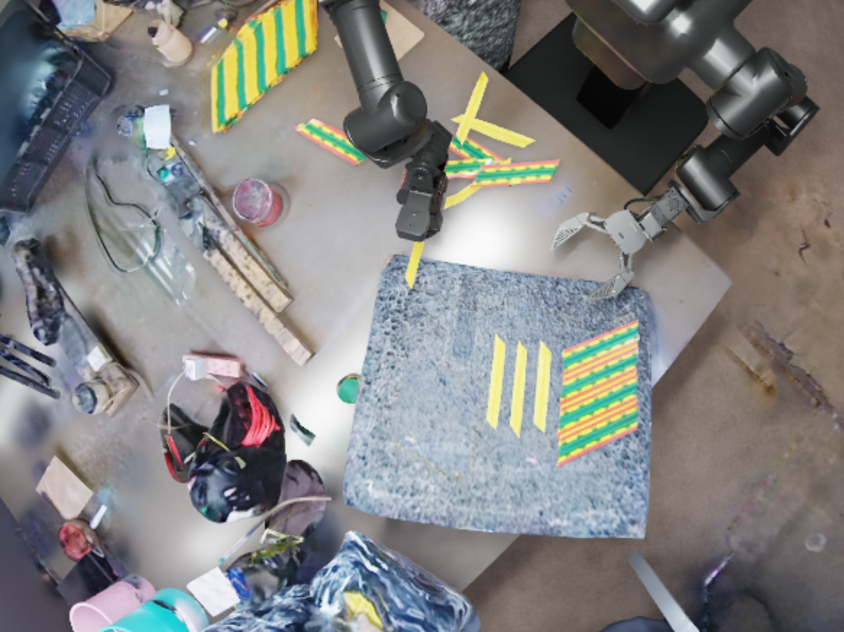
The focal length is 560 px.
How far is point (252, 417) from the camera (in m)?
1.050
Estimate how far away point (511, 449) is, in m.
1.006
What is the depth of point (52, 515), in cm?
104.0
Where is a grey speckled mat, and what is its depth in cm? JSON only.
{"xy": [419, 363], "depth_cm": 107.0}
